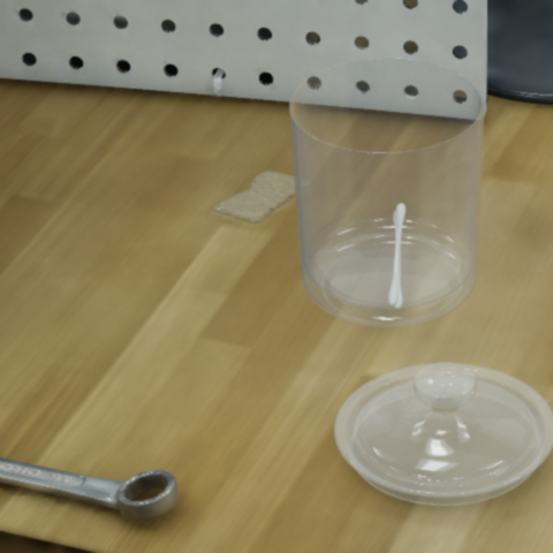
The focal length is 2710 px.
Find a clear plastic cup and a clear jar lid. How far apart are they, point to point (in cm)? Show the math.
Clear plastic cup: at (369, 163), depth ≈ 116.7 cm
Clear jar lid: at (434, 418), depth ≈ 113.0 cm
Offset across the image ≈ 11.2 cm
Depth offset = 116.7 − 113.0 = 3.7 cm
Total distance = √(offset across the image² + depth offset²) = √(11.2² + 3.7²) = 11.8 cm
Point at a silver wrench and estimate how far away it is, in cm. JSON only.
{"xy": [112, 491], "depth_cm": 111.4}
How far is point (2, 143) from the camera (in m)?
1.366
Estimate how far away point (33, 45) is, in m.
1.402
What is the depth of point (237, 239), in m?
1.288
